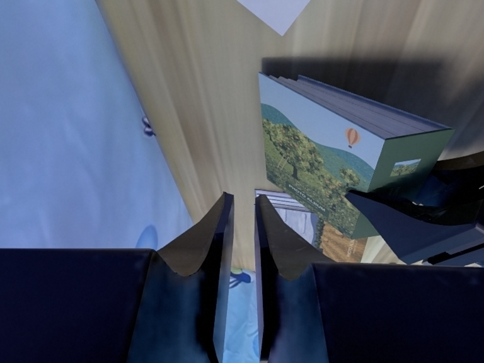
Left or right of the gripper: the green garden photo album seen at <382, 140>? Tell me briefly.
Right, I think.
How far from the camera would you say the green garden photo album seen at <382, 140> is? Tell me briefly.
25.1 cm, roughly.
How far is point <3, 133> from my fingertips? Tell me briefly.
16.8 cm.
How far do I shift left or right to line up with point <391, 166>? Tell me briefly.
12.1 cm to the right, approximately.
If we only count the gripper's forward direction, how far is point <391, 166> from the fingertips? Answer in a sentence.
Point <391, 166> is 9.7 cm ahead.
